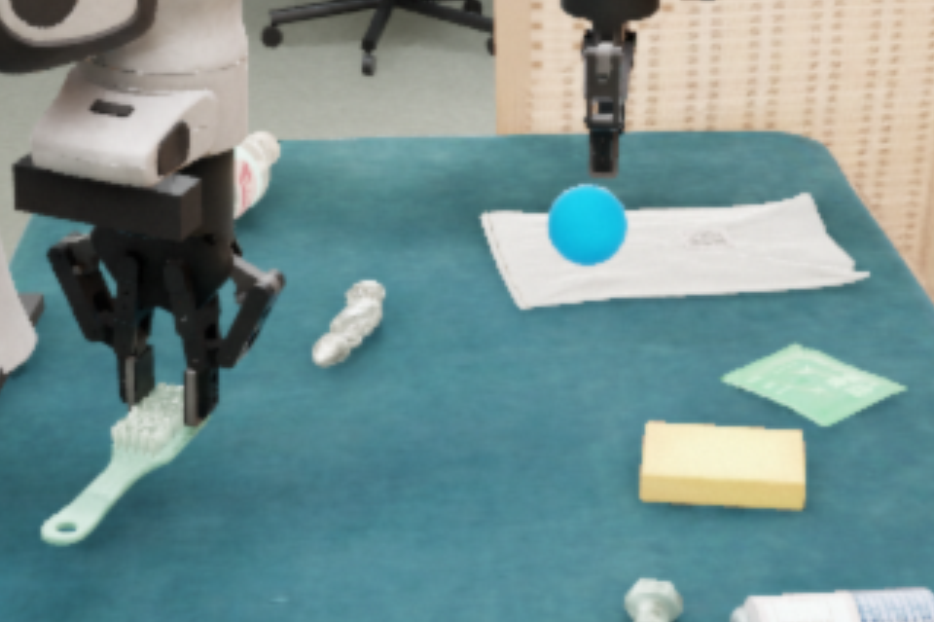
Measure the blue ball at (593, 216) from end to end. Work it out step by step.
True size: about 6.3 cm
Endpoints: (557, 253), (615, 195)
Apparent size = sqrt((615 - 557)^2 + (253 - 195)^2) = 82 px
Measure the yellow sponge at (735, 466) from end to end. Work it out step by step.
True size: about 9.9 cm
Endpoints: (642, 461), (805, 470)
Apparent size = sqrt((805 - 642)^2 + (470 - 461)^2) = 163 px
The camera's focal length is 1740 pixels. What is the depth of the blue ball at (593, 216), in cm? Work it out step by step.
Depth = focal length * true size / apparent size = 1740 * 6.3 / 82 = 133.7 cm
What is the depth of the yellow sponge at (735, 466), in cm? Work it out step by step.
Depth = focal length * true size / apparent size = 1740 * 9.9 / 163 = 105.7 cm
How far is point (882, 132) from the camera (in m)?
1.715
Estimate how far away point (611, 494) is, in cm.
106.5
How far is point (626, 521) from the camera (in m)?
1.039
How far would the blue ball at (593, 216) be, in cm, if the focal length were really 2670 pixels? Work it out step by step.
Depth = focal length * true size / apparent size = 2670 * 6.3 / 82 = 205.1 cm
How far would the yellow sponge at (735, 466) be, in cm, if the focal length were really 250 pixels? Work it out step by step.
Depth = focal length * true size / apparent size = 250 * 9.9 / 163 = 15.2 cm
